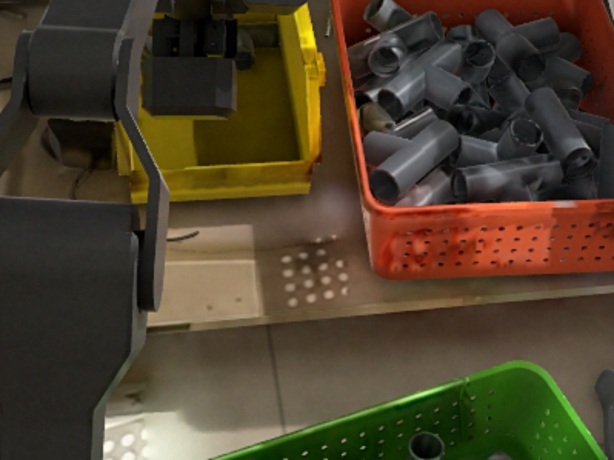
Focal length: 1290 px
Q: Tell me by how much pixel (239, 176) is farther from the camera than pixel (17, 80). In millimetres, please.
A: 359 mm.
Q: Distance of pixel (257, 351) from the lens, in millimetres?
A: 925 mm.
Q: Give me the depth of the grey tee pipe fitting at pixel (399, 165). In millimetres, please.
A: 867 mm.
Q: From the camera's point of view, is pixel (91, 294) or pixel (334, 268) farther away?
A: Pixel (334, 268).
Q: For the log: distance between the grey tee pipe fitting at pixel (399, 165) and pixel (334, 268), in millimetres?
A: 88 mm.
